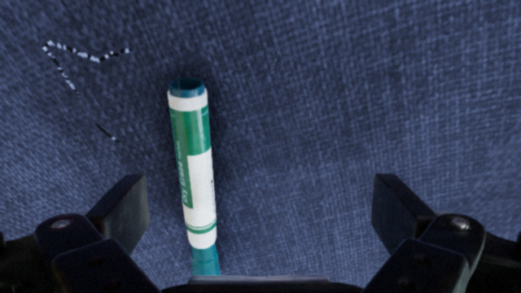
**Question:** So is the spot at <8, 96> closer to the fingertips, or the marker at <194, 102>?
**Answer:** The marker at <194, 102>

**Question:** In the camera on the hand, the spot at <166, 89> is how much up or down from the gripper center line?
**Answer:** Up: 0.037m

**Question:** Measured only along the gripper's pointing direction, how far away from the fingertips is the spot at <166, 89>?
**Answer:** 0.031m

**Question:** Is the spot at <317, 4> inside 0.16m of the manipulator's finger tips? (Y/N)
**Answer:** Y

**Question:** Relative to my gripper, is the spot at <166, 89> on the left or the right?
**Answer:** Left

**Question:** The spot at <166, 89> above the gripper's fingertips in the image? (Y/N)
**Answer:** Y

